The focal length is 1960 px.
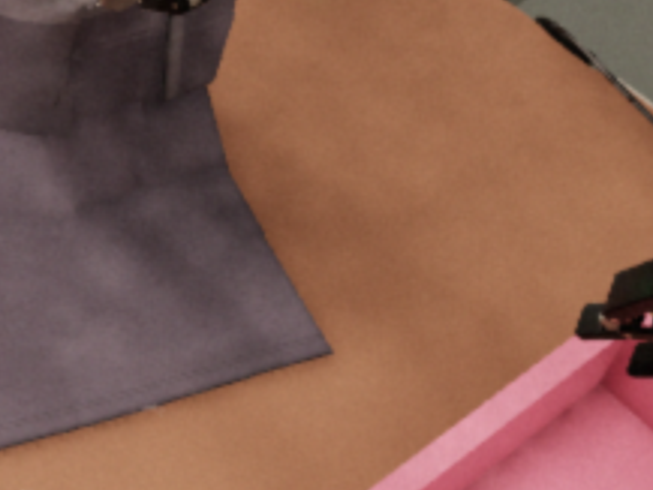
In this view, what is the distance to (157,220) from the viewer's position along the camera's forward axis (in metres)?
1.584

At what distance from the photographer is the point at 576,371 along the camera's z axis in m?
1.499

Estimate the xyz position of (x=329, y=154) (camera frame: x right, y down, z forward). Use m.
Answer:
(0.003, -0.078, 1.691)

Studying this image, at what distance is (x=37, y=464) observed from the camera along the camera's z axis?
141.0 cm

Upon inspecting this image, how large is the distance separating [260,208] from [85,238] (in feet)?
0.520

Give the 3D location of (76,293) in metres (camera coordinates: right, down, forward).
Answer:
(-0.193, 0.037, 1.514)

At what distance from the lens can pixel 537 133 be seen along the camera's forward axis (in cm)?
177.6

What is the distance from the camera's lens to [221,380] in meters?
1.496

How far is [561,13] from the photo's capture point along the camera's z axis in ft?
7.859

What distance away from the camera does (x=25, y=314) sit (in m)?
1.488

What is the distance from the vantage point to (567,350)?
4.940ft

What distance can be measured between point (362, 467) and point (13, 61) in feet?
1.344

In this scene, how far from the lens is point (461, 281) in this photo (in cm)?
163.5

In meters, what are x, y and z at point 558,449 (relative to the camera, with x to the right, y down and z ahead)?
(0.179, 0.158, 1.539)
